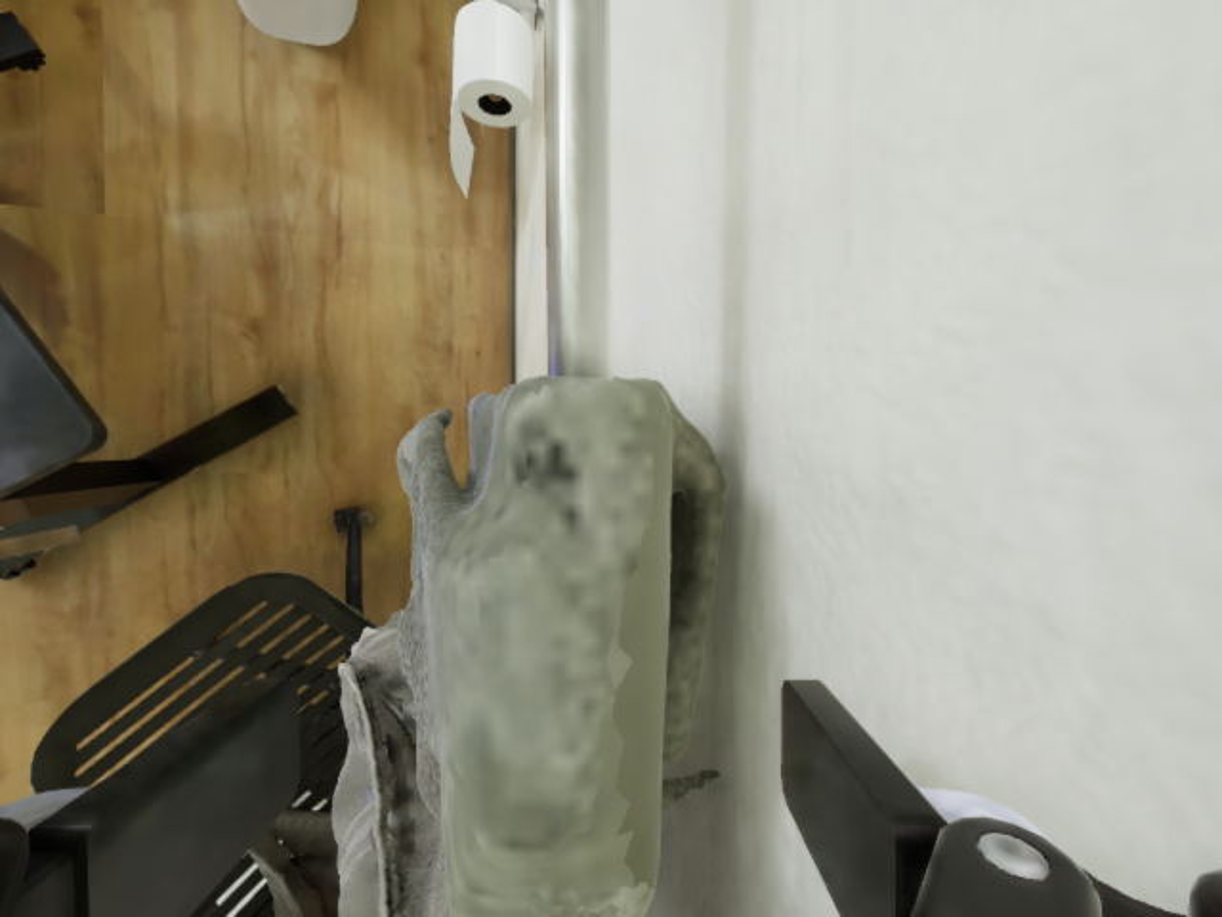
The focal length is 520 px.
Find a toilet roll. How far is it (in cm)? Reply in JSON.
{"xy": [485, 69], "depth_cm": 68.5}
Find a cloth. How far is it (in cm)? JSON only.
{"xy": [516, 776], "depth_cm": 11.8}
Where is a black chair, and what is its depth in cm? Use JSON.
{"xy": [228, 608], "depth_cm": 67.7}
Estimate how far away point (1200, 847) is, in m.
0.073
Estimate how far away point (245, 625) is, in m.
0.687
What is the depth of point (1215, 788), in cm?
7.1
